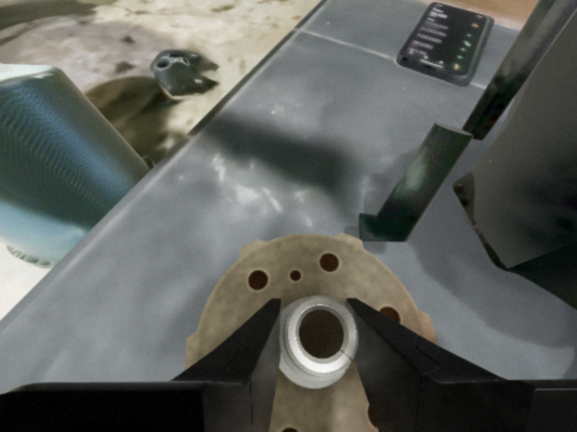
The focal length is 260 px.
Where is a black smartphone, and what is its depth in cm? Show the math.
Pixel: (464, 38)
Edge pixels: (413, 29), (482, 54)
Span in the image = √((482 − 413)² + (54 − 29)²) = 73 px
Real span ≈ 7.8 cm
Depth = focal length × real span ÷ span in the image = 260 × 7.8 ÷ 73 = 27.8 cm
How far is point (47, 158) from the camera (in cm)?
20.1
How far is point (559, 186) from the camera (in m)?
0.088
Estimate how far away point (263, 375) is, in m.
0.065
